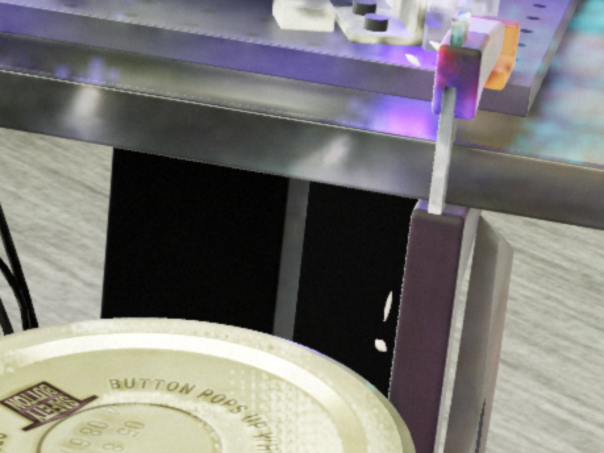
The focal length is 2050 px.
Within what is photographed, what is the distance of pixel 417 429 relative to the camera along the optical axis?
779 mm

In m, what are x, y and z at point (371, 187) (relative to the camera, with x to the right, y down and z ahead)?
(0.026, -0.014, 0.762)

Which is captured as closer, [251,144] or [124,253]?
[251,144]

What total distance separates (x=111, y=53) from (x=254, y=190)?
11.8 cm

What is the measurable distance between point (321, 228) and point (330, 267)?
2.9cm

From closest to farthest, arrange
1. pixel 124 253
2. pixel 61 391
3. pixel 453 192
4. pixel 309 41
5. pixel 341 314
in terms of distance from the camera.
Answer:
pixel 61 391, pixel 453 192, pixel 309 41, pixel 124 253, pixel 341 314

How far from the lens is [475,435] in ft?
2.782

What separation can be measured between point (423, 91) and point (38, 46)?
6.08 inches

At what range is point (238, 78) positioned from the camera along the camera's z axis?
805 mm

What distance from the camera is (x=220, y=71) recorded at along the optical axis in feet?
2.662

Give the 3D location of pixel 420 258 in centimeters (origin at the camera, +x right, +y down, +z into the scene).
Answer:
(4.4, 1.2, 75.7)

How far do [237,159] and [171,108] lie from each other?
0.031m

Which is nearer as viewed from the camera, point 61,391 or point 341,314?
point 61,391

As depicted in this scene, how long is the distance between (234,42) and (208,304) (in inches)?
6.43

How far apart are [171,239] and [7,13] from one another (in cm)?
14.7

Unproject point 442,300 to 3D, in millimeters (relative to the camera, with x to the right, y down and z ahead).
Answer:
(52, 28, 760)

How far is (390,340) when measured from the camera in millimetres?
1428

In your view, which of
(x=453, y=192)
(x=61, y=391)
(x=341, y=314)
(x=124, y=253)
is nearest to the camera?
(x=61, y=391)

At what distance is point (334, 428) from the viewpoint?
0.246 meters

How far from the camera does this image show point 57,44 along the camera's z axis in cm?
82.5

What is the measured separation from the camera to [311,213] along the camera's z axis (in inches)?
55.57

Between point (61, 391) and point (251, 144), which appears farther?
point (251, 144)

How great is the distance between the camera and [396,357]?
2.531 ft
